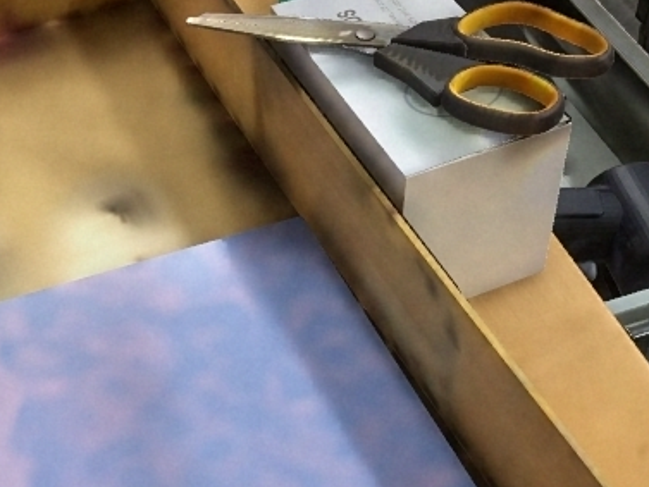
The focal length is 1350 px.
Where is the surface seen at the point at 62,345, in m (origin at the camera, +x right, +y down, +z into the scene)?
(-0.112, 0.044, 0.576)

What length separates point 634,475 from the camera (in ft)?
1.824

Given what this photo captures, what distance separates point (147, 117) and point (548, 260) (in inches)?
8.77

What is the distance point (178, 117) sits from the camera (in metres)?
0.708

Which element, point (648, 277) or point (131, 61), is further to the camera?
point (648, 277)

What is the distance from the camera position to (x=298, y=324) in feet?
1.935

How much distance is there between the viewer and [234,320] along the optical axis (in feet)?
1.935

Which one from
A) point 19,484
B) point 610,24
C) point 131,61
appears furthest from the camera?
point 610,24

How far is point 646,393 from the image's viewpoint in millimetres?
587

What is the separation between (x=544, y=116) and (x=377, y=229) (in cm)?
8.4

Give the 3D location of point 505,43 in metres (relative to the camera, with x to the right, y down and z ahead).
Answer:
(0.079, -0.088, 0.593)

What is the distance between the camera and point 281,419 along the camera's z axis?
55.2 cm

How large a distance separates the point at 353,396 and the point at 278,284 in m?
0.071

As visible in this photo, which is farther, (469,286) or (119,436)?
(469,286)

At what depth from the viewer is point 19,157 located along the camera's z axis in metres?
0.685

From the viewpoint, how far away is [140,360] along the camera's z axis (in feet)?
1.875

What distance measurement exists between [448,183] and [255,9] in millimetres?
266
